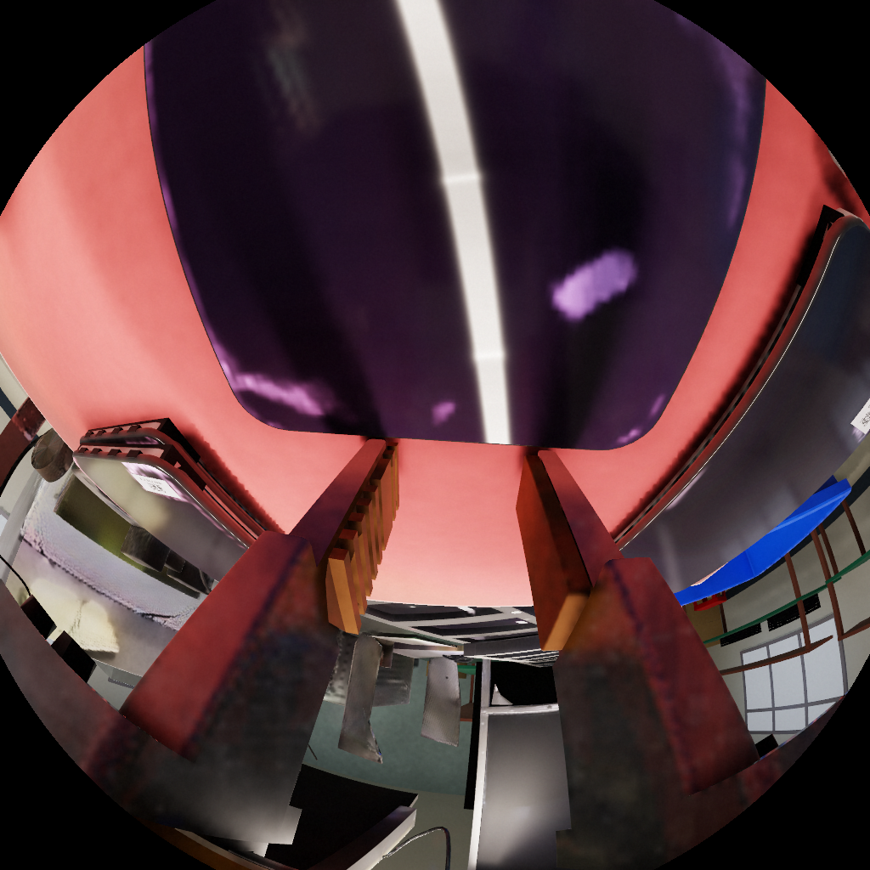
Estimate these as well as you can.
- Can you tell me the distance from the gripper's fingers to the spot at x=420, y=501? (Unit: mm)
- 23mm
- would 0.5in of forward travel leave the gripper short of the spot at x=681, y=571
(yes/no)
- yes
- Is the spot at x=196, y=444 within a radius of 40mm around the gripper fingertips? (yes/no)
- no
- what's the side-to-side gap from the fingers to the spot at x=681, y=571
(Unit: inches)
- 3.9in right
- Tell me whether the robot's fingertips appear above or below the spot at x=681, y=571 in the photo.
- above
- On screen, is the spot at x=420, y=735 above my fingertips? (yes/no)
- no
